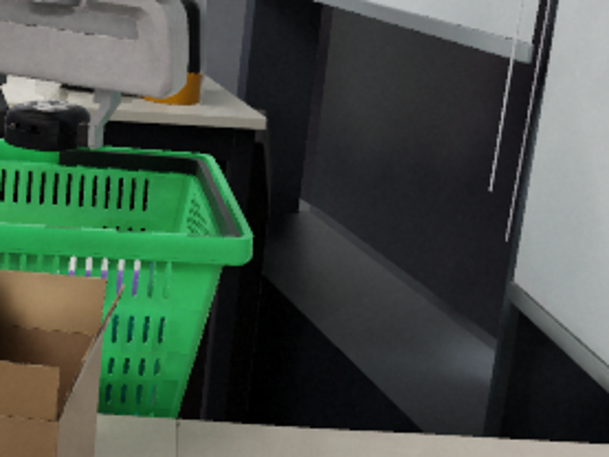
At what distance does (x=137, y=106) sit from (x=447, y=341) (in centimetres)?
77.1

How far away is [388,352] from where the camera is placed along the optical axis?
2357 mm

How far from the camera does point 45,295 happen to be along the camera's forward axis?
2.584 feet

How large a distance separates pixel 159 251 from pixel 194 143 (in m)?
1.363

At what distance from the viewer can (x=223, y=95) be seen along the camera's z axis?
245.4cm

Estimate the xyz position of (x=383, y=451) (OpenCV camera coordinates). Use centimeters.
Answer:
(5.8, 16.4, 91.4)

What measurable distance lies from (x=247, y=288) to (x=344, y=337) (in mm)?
217

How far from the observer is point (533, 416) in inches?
73.99

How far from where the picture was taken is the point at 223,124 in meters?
2.227

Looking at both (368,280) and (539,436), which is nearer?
(539,436)

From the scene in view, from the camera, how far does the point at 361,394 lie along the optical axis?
2246 millimetres

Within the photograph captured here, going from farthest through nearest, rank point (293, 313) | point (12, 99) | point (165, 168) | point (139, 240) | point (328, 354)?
point (293, 313) > point (328, 354) > point (12, 99) > point (165, 168) > point (139, 240)

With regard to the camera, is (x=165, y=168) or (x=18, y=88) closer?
(x=165, y=168)

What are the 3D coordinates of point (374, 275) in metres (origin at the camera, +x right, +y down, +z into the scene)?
(0.162, 0.109, 2.848)

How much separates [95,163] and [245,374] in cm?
140.8

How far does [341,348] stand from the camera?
2.352 m

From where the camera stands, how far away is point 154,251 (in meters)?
0.909
